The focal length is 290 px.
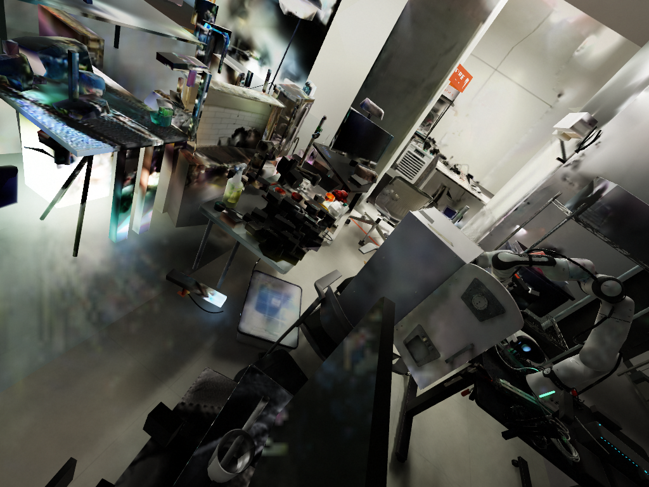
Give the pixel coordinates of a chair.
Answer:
(333, 321)

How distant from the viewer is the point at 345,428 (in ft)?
0.921

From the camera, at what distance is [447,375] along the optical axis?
245.3 centimetres

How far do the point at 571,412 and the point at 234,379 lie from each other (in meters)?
1.334

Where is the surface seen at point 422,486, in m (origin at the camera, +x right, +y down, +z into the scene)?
(0.569, 1.410, 1.661)

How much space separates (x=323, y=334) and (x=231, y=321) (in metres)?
0.659

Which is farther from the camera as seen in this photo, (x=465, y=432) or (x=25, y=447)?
(x=465, y=432)

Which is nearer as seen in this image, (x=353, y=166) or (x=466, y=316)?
(x=466, y=316)

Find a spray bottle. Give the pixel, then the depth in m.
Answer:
[232, 197], 1.616 m

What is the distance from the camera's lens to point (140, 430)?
123.9cm

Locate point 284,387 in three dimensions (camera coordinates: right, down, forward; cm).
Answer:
(-19.4, 70.5, 139.6)

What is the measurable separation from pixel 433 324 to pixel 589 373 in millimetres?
908

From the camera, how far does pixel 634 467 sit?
133.8 cm

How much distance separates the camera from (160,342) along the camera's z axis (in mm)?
1535

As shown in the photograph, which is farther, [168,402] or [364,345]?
[168,402]

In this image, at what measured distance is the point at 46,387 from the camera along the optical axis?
1.194 metres

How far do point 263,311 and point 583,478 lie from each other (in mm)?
1749

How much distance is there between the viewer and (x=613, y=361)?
1.233 meters

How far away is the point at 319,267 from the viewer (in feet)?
8.783
